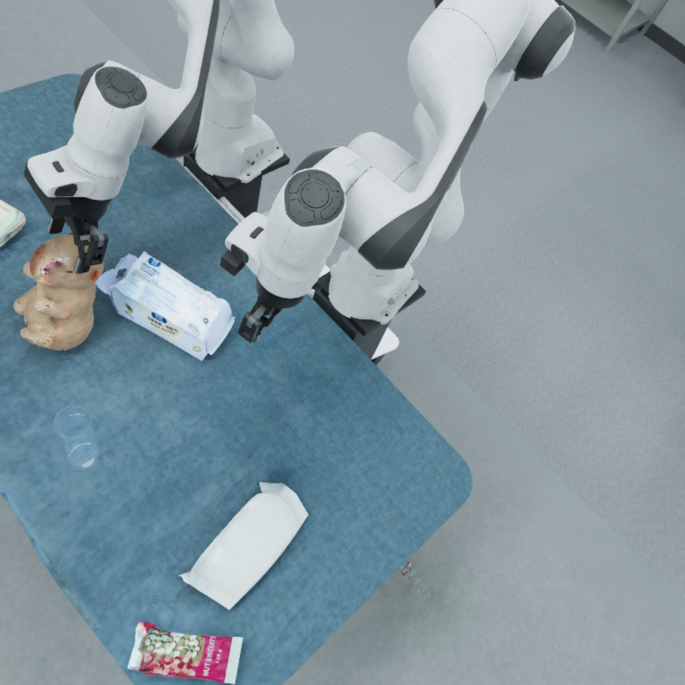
- Compute the depth of the pink snack bag @ (216, 653) in camera coordinates.
- 95.3 centimetres
- Please tell me the depth of the white pouch @ (261, 548) as seen from the camera.
- 105.0 centimetres
- will need to grip the wipes packet @ (143, 285), how wide is it
- 13.2 centimetres
- Jaw opening for the white pouch @ (261, 548)?
- 10.1 centimetres
- Need the white pouch @ (261, 548)'s length.
- 23.2 centimetres
- What would a ruler say the wipes packet @ (143, 285) is, lengthwise?
- 26.9 centimetres
- How far do you reckon the brown capybara plush @ (48, 305) is from the pink snack bag @ (216, 653)?
- 63.5 centimetres
- Can you measure the wipes packet @ (143, 285) to the white pouch @ (261, 548)?
- 53.9 centimetres
